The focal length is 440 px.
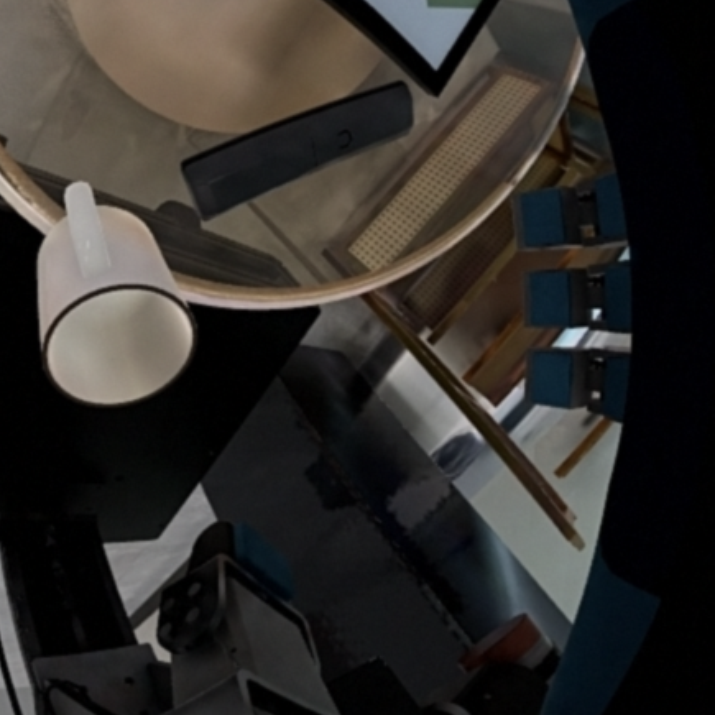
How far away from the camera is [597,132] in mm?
916

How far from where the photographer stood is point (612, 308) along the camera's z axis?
14.3 cm

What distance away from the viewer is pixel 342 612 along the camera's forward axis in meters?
0.74

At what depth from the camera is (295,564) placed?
2.735ft

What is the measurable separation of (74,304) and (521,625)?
63.3cm

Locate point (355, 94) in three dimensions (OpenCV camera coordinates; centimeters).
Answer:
(0.3, -18.0, 26.4)

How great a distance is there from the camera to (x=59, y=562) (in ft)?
1.35

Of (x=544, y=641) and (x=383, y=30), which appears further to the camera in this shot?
(x=544, y=641)

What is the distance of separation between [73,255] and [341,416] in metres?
0.83

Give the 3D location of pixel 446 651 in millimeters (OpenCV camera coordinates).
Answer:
(161, 489, 609)

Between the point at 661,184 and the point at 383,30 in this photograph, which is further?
the point at 383,30

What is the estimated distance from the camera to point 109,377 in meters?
0.22

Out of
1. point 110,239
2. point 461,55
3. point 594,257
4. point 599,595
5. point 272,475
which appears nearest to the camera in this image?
point 599,595

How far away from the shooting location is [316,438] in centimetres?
84.9

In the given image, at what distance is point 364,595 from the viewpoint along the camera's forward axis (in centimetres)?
72.3

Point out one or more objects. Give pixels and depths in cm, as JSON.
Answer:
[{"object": "dark rectangular bar", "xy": [286, 158], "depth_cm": 24.8}, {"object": "brown wooden rack", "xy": [392, 295], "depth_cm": 107.8}, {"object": "white mug", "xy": [109, 290], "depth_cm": 16.2}]

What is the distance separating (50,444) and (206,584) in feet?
1.58
